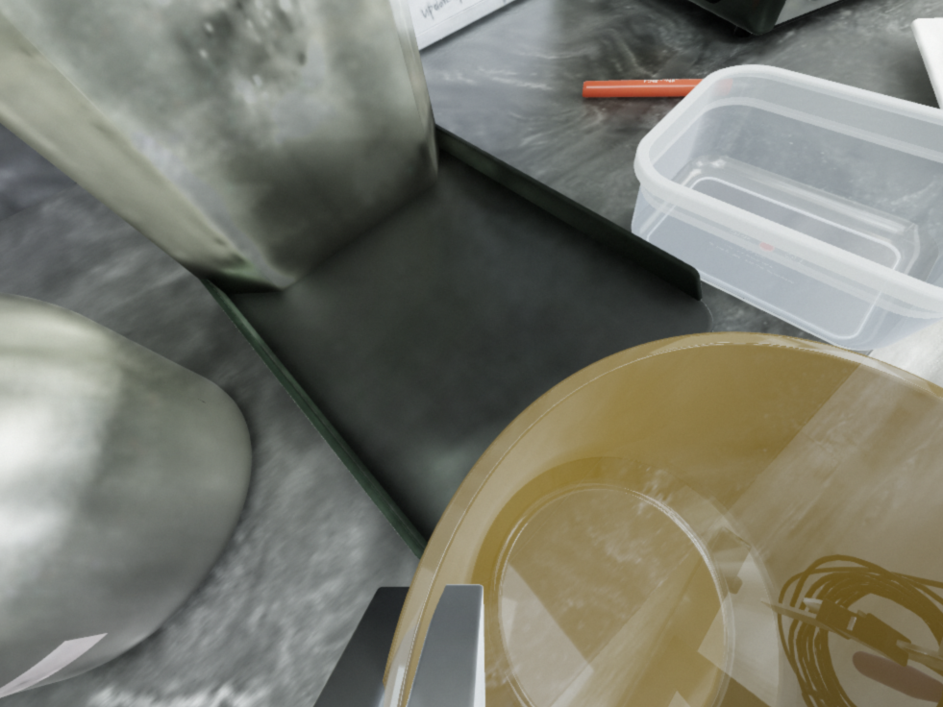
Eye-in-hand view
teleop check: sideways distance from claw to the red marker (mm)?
Right 147 millimetres.
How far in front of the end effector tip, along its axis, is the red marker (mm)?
254 millimetres.
